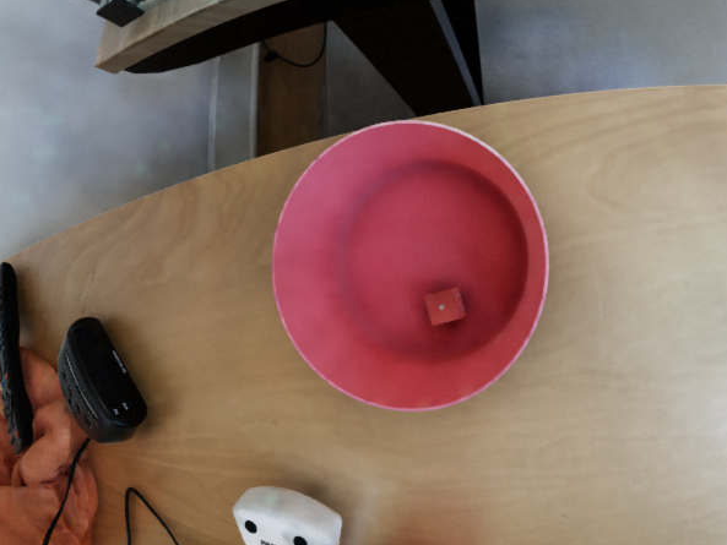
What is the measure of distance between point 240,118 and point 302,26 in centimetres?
83.2

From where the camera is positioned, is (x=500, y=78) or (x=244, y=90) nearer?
(x=500, y=78)

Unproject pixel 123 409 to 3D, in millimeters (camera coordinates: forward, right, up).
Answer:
(283, -183, -98)

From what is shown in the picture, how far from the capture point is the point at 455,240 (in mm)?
208

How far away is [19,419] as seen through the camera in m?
0.329

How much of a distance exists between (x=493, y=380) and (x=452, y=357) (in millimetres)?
51

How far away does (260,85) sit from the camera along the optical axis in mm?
1200

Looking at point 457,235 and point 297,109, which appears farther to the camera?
point 297,109

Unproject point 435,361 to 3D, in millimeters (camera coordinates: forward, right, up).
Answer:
(208, 35, -44)

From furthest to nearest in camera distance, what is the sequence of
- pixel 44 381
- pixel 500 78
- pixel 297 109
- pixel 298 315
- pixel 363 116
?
pixel 297 109
pixel 363 116
pixel 500 78
pixel 44 381
pixel 298 315

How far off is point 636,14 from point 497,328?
106.4cm

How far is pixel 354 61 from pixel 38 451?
42.63 inches

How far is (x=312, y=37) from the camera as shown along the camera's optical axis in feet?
3.725

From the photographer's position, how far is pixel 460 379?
0.178 meters

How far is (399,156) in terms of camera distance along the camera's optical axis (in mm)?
203

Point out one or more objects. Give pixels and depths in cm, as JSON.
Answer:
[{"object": "pink bowl", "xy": [368, 200], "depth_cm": 22.7}, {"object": "black remote", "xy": [12, 363], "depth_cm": 35.3}]

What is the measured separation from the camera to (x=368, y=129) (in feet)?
0.579

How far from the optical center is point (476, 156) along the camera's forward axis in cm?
17.4
